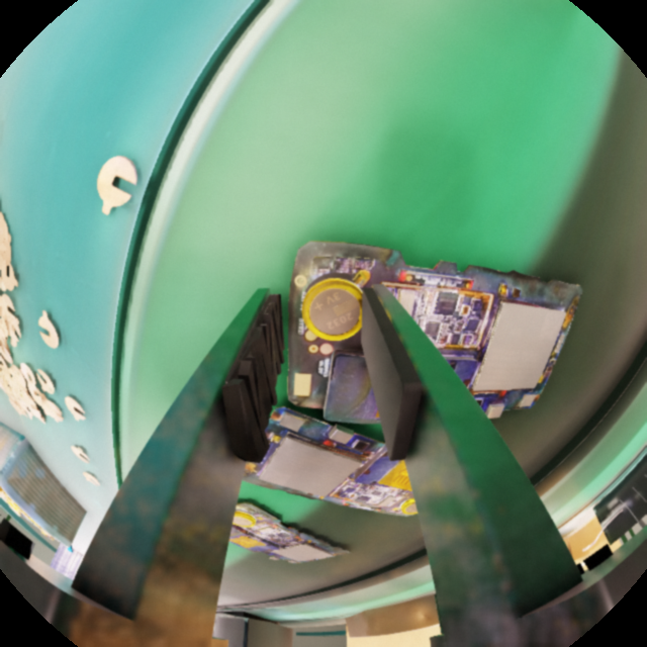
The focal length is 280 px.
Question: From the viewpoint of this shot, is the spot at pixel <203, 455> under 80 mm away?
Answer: Yep

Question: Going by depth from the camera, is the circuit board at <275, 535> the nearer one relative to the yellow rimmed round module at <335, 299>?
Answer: Nope

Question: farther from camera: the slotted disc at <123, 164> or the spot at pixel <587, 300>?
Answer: The spot at pixel <587, 300>

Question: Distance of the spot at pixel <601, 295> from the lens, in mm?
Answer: 95 mm

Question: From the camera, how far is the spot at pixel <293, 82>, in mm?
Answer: 65 mm

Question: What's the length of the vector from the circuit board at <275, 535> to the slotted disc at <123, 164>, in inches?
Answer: 9.6 in

